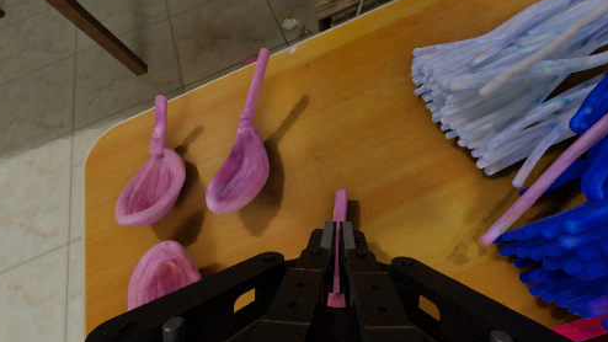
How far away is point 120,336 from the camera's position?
72 mm

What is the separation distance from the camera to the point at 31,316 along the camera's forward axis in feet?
2.51

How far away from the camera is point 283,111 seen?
21.8 centimetres

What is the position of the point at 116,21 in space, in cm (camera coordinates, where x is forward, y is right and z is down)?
(118.0, -77.4, -63.9)

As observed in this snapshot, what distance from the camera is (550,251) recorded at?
3.67 inches

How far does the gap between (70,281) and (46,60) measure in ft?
3.12

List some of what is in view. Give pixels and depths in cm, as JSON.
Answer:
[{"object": "light pink petal", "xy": [145, 192], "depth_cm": 21.2}]

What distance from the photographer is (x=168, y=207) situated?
0.19m

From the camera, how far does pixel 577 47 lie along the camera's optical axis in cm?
14.2

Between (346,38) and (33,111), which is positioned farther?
(33,111)

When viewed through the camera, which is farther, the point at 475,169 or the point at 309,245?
the point at 475,169

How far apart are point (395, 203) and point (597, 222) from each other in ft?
0.32

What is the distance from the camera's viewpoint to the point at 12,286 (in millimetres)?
815

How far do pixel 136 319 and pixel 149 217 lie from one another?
11.5 cm

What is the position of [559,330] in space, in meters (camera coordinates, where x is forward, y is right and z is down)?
(0.118, 0.132, 0.081)

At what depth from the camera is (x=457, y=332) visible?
0.249ft

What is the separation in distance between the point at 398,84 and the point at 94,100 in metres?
1.18

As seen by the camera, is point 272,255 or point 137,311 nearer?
point 137,311
